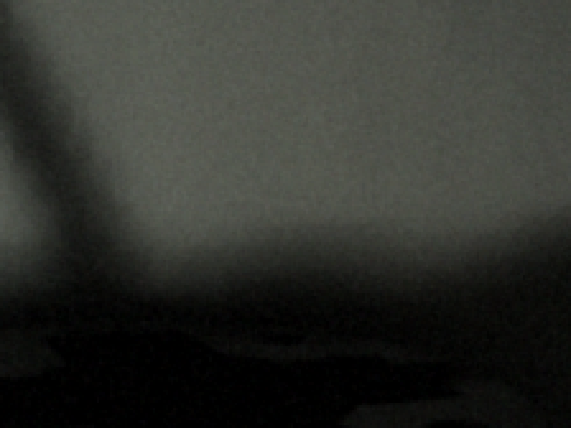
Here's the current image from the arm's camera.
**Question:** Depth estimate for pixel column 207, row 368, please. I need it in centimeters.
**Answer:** It's 12.2 cm away.

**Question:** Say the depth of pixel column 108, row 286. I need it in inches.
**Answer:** Close to 5.3 in.

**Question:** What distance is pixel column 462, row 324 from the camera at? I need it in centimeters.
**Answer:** Somewhere near 13.9 cm.

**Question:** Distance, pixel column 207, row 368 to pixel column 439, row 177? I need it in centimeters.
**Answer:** That's roughly 3.9 cm.

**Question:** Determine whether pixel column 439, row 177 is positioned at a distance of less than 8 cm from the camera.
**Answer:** No

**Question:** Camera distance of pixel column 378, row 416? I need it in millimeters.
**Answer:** I'd estimate 98 mm.

